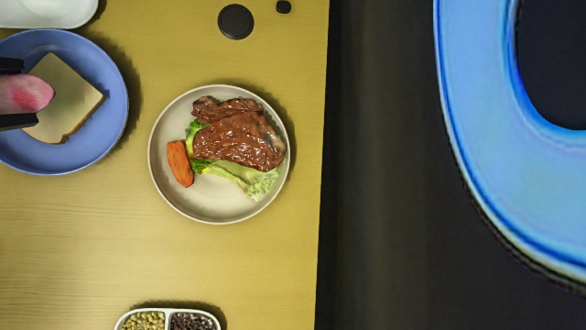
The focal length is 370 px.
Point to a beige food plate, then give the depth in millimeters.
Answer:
(218, 204), 577 millimeters

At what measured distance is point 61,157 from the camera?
0.547 metres

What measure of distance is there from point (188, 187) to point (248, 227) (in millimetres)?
113

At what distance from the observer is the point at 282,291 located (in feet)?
1.948

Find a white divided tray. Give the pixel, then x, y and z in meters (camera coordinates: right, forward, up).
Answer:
(119, 324), at (-0.251, 0.540, -0.230)

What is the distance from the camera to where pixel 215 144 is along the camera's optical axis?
0.556m

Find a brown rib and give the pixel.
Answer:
[214, 109]

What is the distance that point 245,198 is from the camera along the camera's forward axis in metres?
0.584

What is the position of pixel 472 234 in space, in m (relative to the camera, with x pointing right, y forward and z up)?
(0.133, 0.276, -0.051)

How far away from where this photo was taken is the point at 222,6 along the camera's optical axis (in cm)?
59.4

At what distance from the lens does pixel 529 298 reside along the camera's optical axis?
0.716 ft

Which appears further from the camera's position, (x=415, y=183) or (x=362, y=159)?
(x=362, y=159)

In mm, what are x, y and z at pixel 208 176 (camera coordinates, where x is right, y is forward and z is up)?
(-131, 577, -18)

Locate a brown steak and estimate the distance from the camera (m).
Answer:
(244, 134), 0.555 m

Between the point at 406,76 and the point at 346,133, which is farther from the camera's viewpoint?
the point at 346,133

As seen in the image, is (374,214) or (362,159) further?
(362,159)

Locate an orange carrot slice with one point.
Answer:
[180, 172]

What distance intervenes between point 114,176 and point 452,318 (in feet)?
1.597

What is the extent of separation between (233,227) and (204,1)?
36.1cm

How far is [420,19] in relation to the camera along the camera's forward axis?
1.130 ft

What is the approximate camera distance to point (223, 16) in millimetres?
592

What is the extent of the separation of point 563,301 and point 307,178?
431 mm
